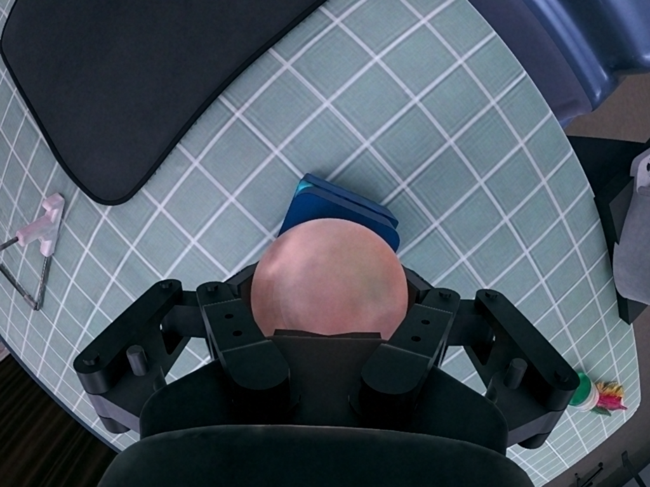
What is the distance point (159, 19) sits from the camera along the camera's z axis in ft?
0.554

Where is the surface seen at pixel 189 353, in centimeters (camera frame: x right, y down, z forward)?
(-12.8, 10.4, 26.5)

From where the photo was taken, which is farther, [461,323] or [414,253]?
[414,253]

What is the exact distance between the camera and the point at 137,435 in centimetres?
32.3

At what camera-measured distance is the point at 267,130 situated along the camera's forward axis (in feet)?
0.664

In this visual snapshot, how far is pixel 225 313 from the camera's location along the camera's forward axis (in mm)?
83

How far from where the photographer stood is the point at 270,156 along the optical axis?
0.208 metres

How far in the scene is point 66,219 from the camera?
225 mm

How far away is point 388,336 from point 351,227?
0.042 m

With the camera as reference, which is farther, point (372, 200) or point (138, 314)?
point (372, 200)

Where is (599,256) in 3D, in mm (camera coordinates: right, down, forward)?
(269, 13, 225)

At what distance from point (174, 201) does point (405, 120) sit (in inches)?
7.06

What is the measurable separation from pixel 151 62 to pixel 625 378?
0.679 metres

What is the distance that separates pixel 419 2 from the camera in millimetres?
168

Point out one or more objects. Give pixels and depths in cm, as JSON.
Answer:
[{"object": "colourful toy", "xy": [593, 395], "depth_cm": 24.2}, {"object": "pale pink connector", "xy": [54, 206], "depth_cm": 20.6}]

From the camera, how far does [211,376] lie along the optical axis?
6.6 centimetres

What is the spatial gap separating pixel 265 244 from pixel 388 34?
0.175 metres

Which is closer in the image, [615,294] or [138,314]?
[138,314]
